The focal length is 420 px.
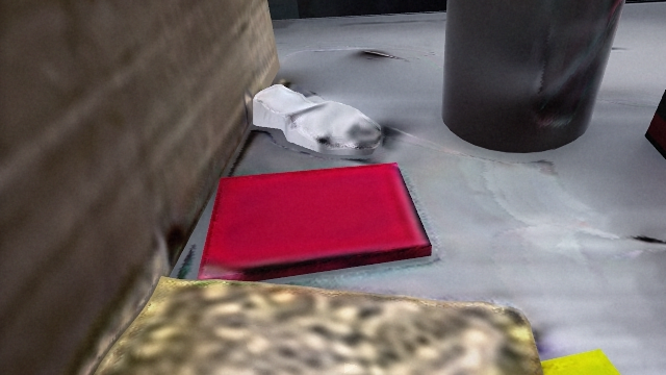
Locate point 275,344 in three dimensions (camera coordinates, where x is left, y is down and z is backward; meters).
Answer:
(0.022, 0.059, -0.158)

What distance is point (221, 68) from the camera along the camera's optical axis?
276 millimetres

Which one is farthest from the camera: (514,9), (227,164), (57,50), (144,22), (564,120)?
(227,164)

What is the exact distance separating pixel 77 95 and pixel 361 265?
13.8 centimetres

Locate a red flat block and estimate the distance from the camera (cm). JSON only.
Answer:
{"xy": [375, 198], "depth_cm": 23.5}

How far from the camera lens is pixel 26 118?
0.427ft

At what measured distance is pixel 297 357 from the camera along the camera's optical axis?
0.15 m

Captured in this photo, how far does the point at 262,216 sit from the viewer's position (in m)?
0.23

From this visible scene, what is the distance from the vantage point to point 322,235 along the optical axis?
215mm

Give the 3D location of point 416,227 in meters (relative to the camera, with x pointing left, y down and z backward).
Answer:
(-0.042, 0.020, -0.213)

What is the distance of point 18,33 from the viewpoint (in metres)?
0.13

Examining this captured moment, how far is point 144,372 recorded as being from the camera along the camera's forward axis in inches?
5.94

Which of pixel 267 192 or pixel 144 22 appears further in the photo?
pixel 267 192

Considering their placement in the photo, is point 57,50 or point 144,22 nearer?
point 57,50

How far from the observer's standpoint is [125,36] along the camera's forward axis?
0.18m

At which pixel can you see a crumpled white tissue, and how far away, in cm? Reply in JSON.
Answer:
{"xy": [311, 129], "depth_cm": 29.1}

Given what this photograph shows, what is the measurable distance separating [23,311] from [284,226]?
4.68 inches

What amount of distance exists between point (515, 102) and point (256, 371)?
7.79 inches

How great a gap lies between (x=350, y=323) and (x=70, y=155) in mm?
119
